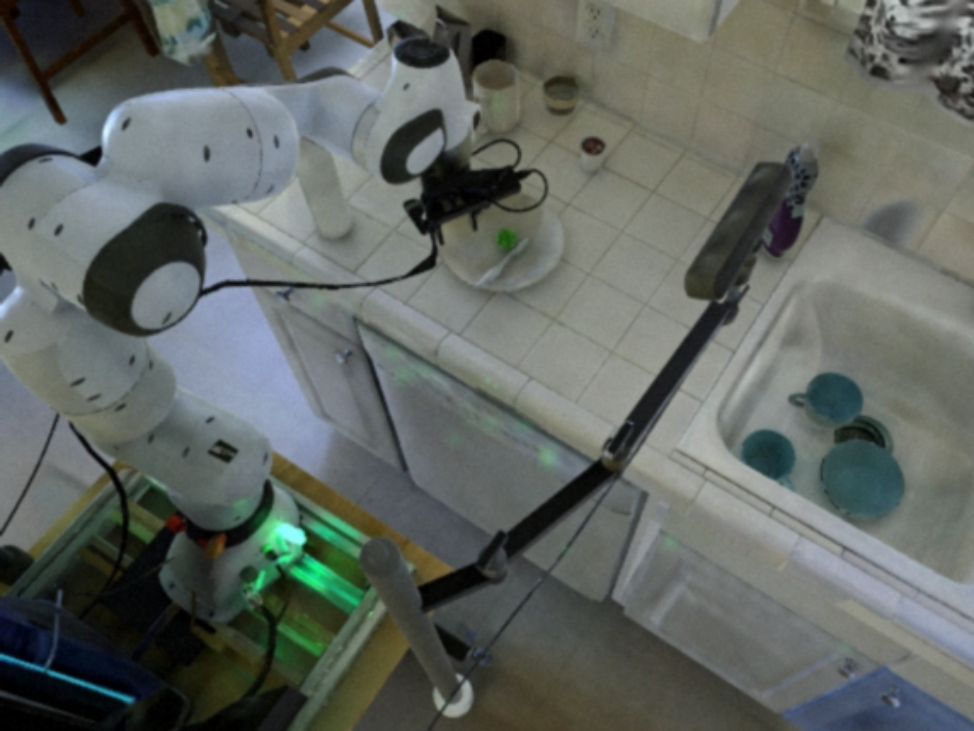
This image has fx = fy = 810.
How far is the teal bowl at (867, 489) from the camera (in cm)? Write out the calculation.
Real size ≈ 13.9 cm
Edge pixels: (820, 479), (904, 479)
Apparent size = 904 − 820 = 84 px
Distance = focal length × real size ÷ apparent size = 810 × 13.9 ÷ 84 = 134.0 cm
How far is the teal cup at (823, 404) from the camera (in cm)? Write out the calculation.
Real size ≈ 10.8 cm
Edge pixels: (809, 419), (850, 378)
Apparent size = √((850 − 809)² + (419 − 378)²) = 58 px
Distance = focal length × real size ÷ apparent size = 810 × 10.8 ÷ 58 = 150.8 cm
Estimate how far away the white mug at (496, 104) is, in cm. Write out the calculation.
Real size ≈ 12.9 cm
Edge pixels: (496, 59), (496, 132)
Apparent size = 132 − 59 = 73 px
Distance = focal length × real size ÷ apparent size = 810 × 12.9 ÷ 73 = 143.1 cm
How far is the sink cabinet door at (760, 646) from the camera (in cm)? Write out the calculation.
Real size ≈ 40.8 cm
Edge pixels: (640, 573), (830, 689)
Apparent size = √((830 − 640)² + (689 − 573)²) = 223 px
Distance = focal length × real size ÷ apparent size = 810 × 40.8 ÷ 223 = 148.2 cm
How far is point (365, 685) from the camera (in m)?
1.208
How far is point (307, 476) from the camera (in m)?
1.368
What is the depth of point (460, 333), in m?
1.329
